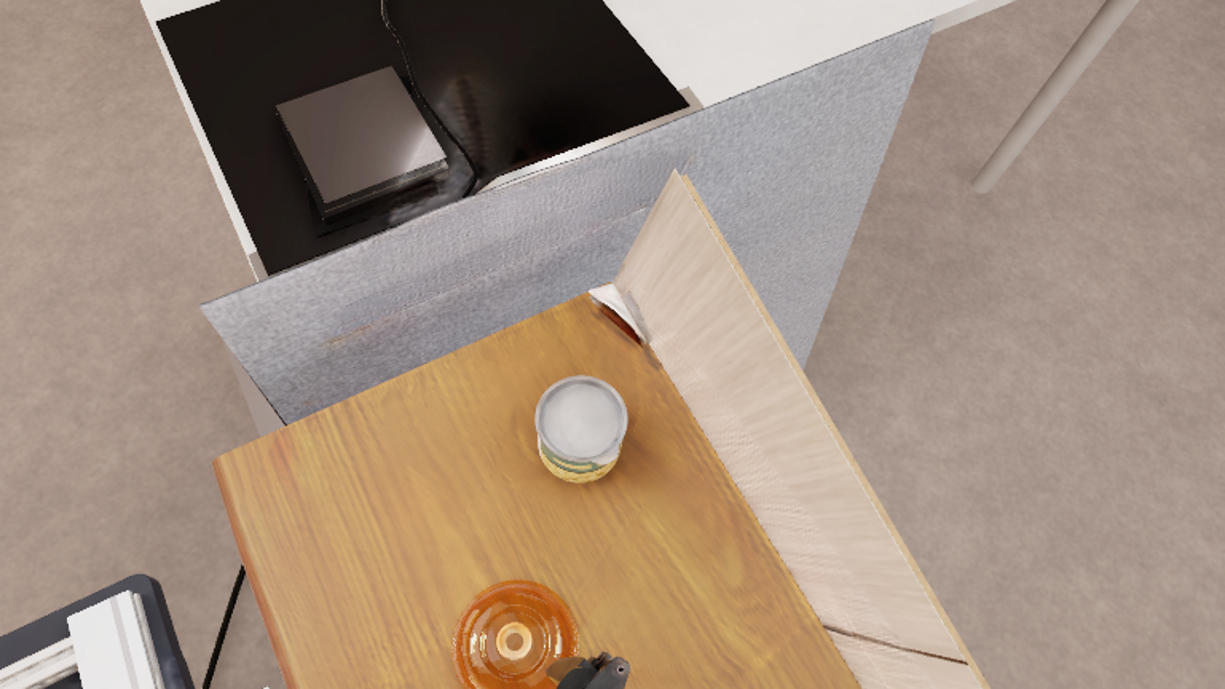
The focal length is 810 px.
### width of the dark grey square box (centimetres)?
11.6 cm

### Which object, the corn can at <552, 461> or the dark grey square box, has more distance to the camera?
the dark grey square box

